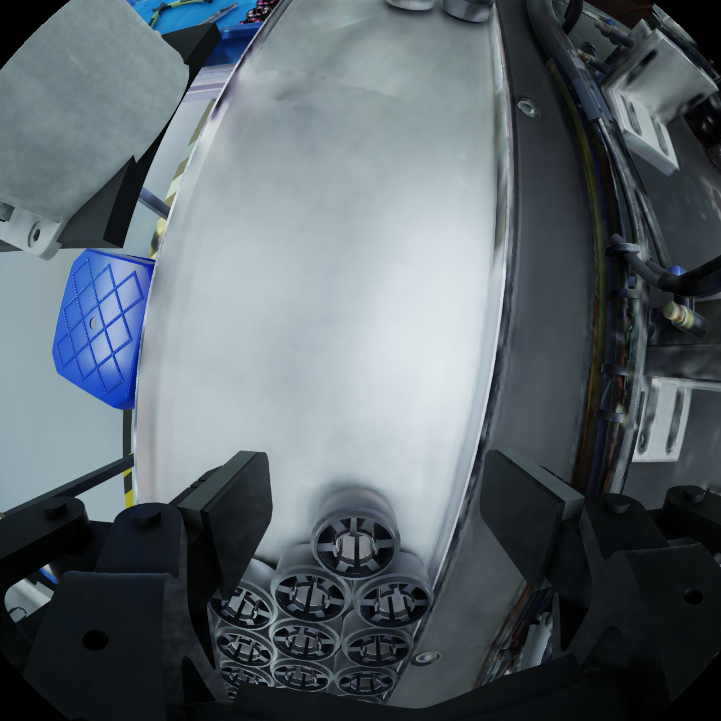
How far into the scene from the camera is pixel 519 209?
0.374ft

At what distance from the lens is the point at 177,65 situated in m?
0.104

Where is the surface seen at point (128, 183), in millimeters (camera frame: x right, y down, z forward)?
(-121, -92, 117)

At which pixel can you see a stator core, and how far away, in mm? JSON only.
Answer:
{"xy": [295, 565], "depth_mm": 111}

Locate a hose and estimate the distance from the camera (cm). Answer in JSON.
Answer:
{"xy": [710, 281], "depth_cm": 5.1}

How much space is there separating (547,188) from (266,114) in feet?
0.471

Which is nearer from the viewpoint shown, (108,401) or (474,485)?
(474,485)

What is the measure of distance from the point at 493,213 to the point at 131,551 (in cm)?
16.5

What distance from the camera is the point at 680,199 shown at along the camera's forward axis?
0.114 m

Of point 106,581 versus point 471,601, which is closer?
point 106,581

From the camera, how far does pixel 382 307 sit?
0.129 metres

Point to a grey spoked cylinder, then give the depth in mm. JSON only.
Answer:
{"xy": [373, 551], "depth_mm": 117}

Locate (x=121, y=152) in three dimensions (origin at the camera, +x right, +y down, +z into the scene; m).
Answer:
(-0.121, -0.106, 0.105)

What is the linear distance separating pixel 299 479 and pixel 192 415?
0.056 m

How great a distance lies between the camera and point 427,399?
0.428 ft

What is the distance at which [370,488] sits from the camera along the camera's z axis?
0.131 metres

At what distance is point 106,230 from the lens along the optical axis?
0.371 ft

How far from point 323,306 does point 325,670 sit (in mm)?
188

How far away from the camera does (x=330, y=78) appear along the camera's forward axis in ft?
0.414
